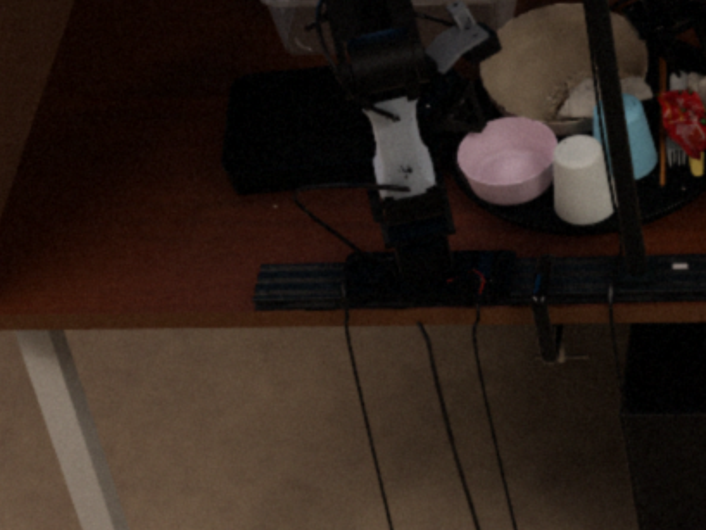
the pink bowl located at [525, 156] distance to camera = 382 cm
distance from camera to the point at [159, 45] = 411 cm
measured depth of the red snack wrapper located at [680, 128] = 376 cm
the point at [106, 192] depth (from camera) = 392 cm
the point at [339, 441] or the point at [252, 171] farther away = the point at [339, 441]
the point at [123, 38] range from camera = 413 cm
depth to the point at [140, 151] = 396 cm
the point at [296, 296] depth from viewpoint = 370 cm
